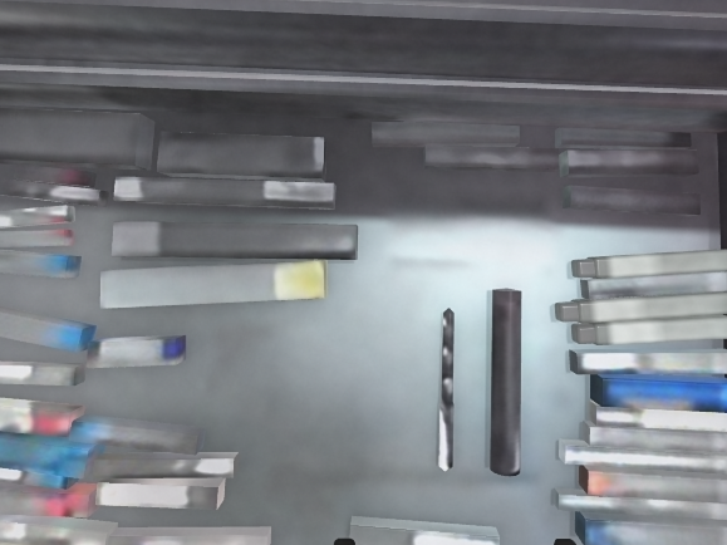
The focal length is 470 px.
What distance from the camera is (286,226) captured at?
0.330 meters

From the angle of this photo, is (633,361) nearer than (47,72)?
No

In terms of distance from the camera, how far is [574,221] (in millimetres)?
341

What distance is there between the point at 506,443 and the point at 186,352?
23.7 centimetres

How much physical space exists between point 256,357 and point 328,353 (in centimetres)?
5.2

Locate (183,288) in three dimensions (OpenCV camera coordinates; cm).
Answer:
(-12.3, 0.7, 33.6)

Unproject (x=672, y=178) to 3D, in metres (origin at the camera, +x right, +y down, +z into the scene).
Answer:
(0.238, -0.074, 0.335)

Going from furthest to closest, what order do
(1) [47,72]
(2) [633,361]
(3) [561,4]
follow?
(2) [633,361]
(1) [47,72]
(3) [561,4]

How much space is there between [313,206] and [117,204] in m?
0.152

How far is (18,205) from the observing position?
363 mm

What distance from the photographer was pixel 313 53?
18.5 centimetres

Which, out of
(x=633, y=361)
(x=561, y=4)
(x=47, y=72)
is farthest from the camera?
(x=633, y=361)

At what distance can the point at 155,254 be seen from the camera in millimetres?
335

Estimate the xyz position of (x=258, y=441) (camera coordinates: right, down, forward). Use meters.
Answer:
(-0.074, 0.116, 0.362)

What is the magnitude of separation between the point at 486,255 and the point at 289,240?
0.146m

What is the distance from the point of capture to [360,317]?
0.353m

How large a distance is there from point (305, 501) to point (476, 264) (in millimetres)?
209

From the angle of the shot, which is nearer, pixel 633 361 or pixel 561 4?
pixel 561 4

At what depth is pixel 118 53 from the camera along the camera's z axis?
0.198 meters

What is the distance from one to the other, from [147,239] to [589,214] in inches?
12.71

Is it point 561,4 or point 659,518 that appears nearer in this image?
point 561,4

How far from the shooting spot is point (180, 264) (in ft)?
1.176

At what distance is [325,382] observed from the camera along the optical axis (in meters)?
0.357
